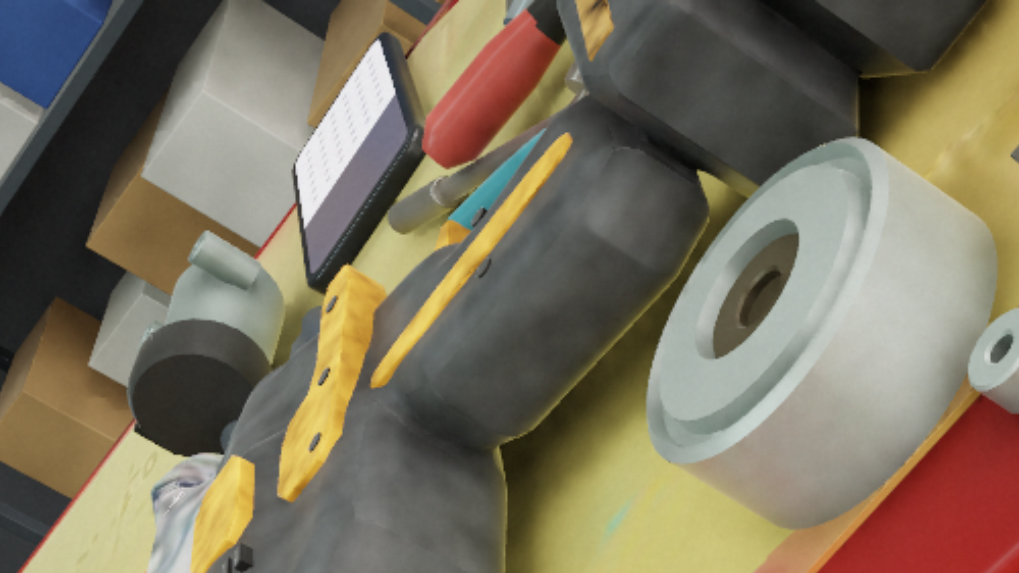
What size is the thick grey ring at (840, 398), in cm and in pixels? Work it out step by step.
Actual size ≈ 7.5 cm
Edge pixels: (672, 462), (988, 228)
Apparent size = sqrt((988 - 672)^2 + (462 - 228)^2) = 393 px
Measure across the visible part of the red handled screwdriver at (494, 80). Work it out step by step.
Actual size ≈ 2.2 cm
Edge pixels: (471, 61), (522, 103)
Apparent size = sqrt((522 - 471)^2 + (103 - 61)^2) = 66 px
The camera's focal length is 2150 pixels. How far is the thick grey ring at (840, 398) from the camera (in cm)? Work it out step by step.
Distance from the camera = focal length * actual size / apparent size = 2150 * 7.5 / 393 = 41.0 cm
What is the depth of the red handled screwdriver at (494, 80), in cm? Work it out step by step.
Distance from the camera = focal length * actual size / apparent size = 2150 * 2.2 / 66 = 71.7 cm
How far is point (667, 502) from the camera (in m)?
0.484
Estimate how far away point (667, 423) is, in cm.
43.8
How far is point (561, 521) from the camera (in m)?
0.531
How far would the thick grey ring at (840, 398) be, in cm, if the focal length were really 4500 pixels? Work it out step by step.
Distance from the camera = focal length * actual size / apparent size = 4500 * 7.5 / 393 = 85.9 cm
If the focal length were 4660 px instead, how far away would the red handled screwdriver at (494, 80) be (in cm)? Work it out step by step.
Distance from the camera = focal length * actual size / apparent size = 4660 * 2.2 / 66 = 155.3 cm
